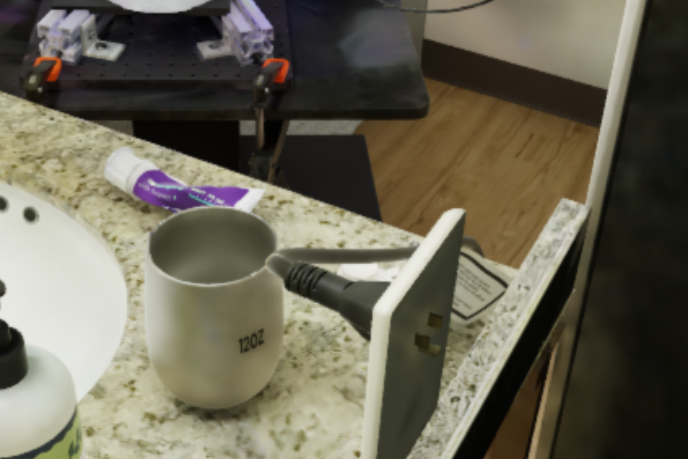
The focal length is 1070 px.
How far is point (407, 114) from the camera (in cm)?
121.9
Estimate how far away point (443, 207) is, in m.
2.306
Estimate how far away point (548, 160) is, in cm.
248.3
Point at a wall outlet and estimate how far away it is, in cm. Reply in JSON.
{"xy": [409, 386], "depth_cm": 42.7}
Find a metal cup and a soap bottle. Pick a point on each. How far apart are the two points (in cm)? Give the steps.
Metal cup: pixel (212, 347), depth ≈ 62.9 cm
Soap bottle: pixel (20, 443), depth ≈ 50.5 cm
Difference across the image ≈ 7.8 cm
Depth difference = 62.9 - 50.5 = 12.4 cm
Total distance = √(difference across the image² + depth difference²) = √(7.8² + 12.4²) = 14.6 cm
